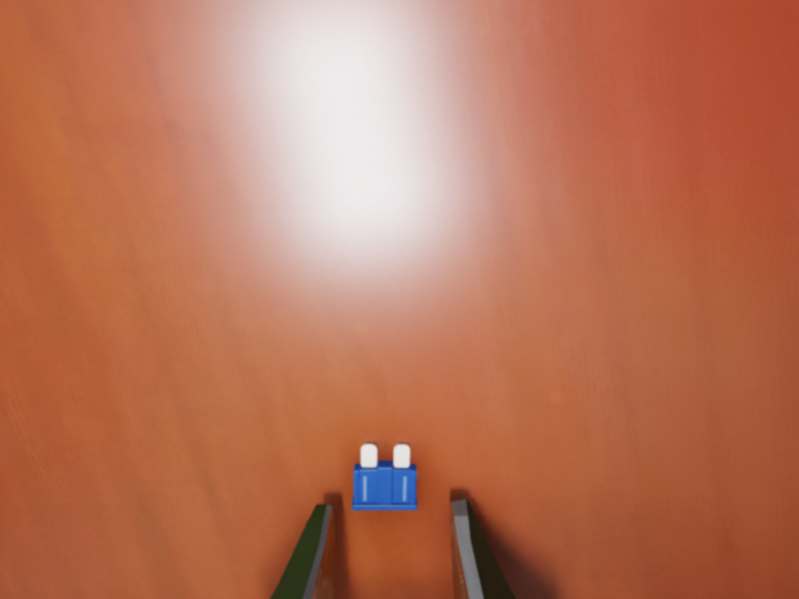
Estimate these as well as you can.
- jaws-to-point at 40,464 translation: 4 in to the left / 1 in up / 0 in forward
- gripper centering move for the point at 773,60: 4 in to the right / 5 in up
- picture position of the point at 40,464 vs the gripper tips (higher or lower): higher
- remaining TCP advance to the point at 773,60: 1 in
